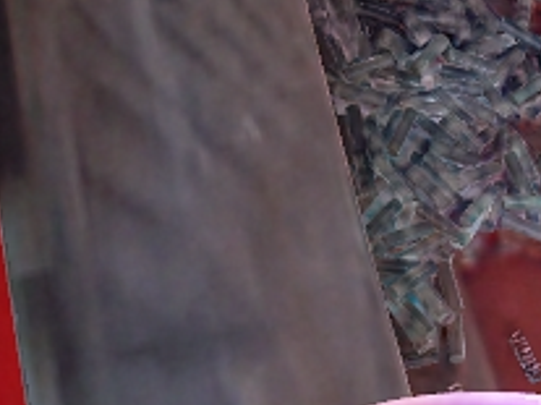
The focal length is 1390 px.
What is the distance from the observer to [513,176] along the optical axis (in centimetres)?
19.9

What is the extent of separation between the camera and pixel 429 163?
0.650 ft

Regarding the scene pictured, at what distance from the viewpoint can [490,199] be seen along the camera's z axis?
19.4 centimetres

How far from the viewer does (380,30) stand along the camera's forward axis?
0.695 ft

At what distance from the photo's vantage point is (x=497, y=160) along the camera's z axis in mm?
198
